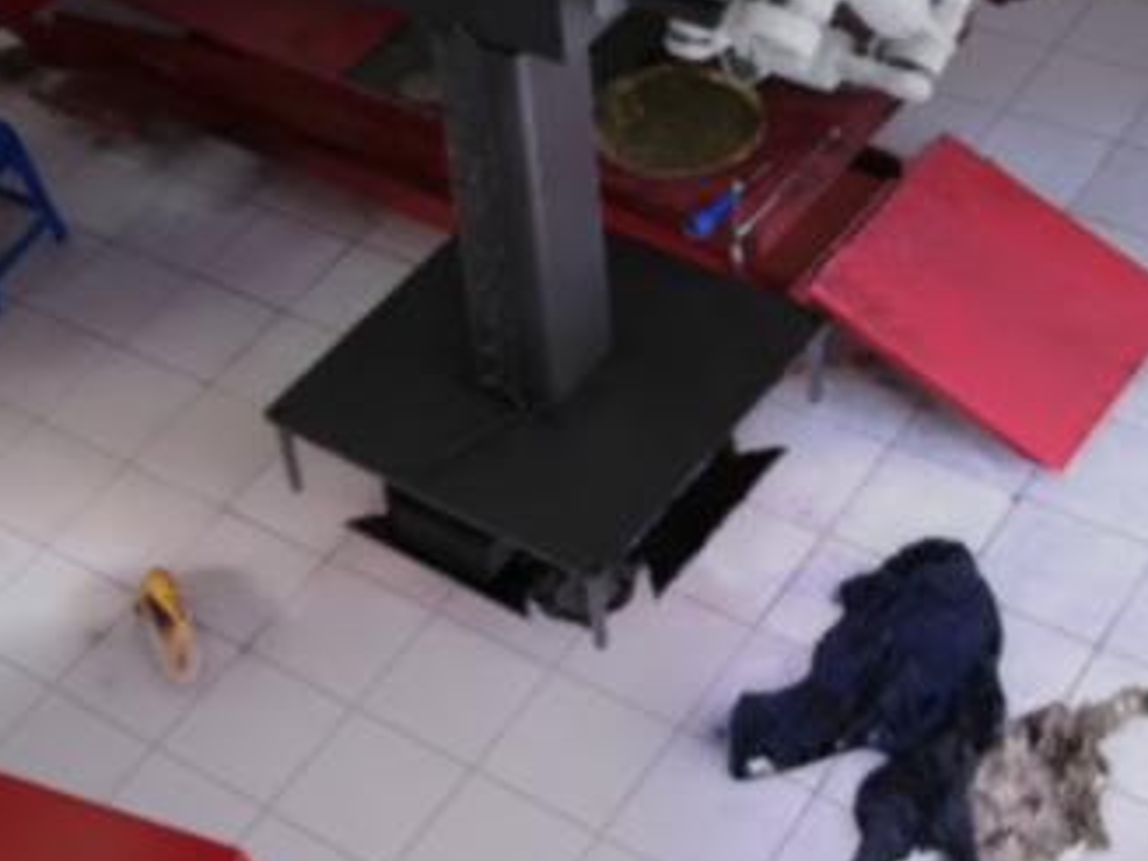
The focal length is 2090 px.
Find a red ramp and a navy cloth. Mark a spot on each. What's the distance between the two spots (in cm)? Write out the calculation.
Red ramp: at (922, 299), depth: about 311.8 cm
Navy cloth: at (925, 701), depth: about 274.3 cm
Offset across the image: about 56.7 cm
Depth offset = 311.8 - 274.3 = 37.5 cm
Total distance = sqrt(offset across the image^2 + depth offset^2) = sqrt(56.7^2 + 37.5^2) = 68.0 cm
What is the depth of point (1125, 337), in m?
3.134
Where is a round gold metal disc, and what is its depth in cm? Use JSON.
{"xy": [645, 113], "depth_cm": 318.8}
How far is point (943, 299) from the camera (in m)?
3.124
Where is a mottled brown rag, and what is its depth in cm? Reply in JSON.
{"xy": [1013, 820], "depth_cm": 260.5}
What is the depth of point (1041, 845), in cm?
257.4
